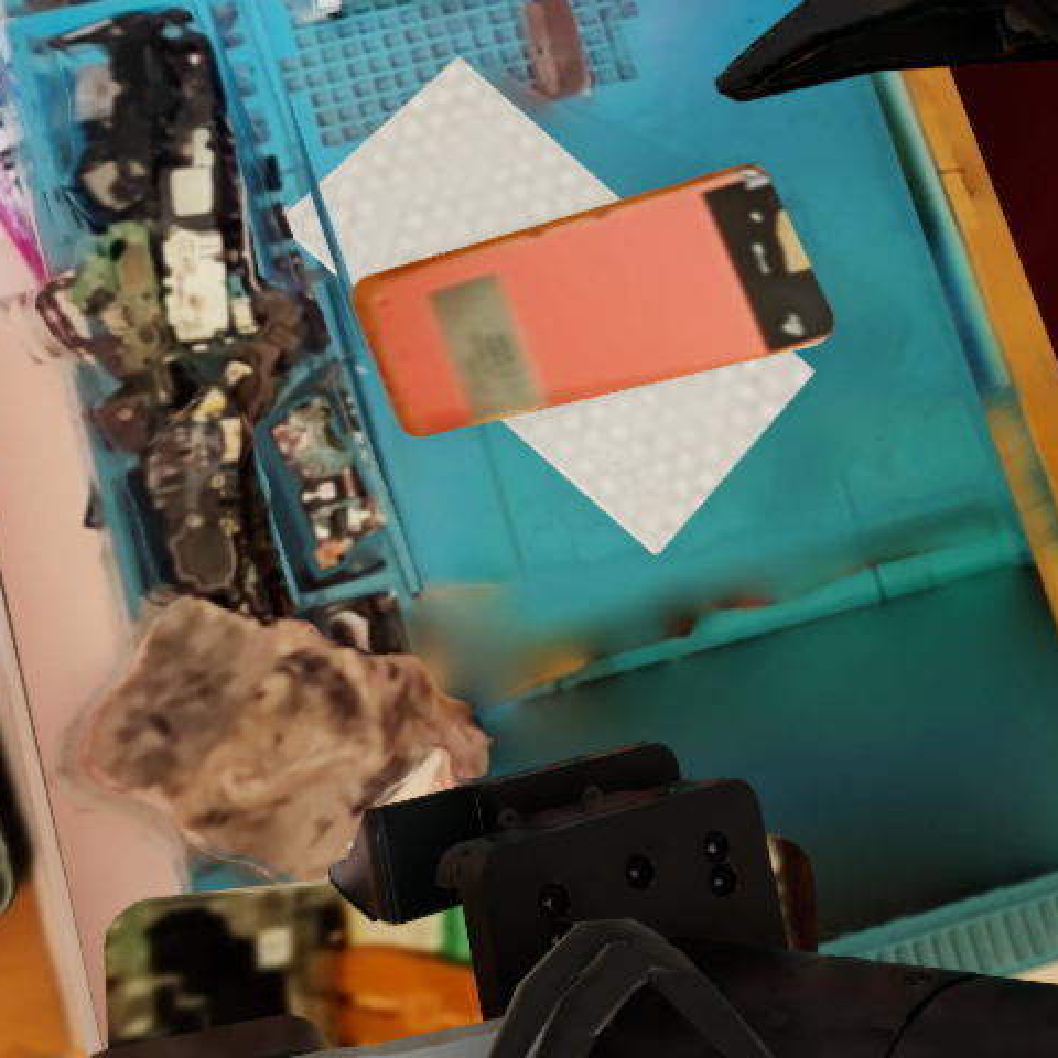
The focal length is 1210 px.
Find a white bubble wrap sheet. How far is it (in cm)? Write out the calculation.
Location: (441, 155)
Opposite edges: (323, 198), (539, 128)
Size in pixels = sqrt((539 - 323)^2 + (198 - 128)^2) = 227 px
Actual size: about 8.5 cm
Distance = focal length * actual size / size in pixels = 1210 * 8.5 / 227 = 45.3 cm
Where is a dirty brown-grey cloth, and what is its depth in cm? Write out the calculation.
Location: (258, 792)
Opposite edges: (218, 858), (350, 645)
Size in pixels = sqrt((350 - 218)^2 + (858 - 645)^2) = 251 px
Actual size: about 8.1 cm
Distance = focal length * actual size / size in pixels = 1210 * 8.1 / 251 = 39.0 cm
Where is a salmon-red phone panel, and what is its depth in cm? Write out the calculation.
Location: (649, 311)
Opposite edges: (379, 373), (802, 247)
Size in pixels = sqrt((802 - 379)^2 + (373 - 247)^2) = 441 px
Actual size: about 16.1 cm
Distance = focal length * actual size / size in pixels = 1210 * 16.1 / 441 = 44.2 cm
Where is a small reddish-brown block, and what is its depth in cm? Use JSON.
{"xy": [560, 62], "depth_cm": 45.7}
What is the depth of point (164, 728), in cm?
39.6
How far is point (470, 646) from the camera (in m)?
0.420
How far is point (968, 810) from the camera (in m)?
0.419
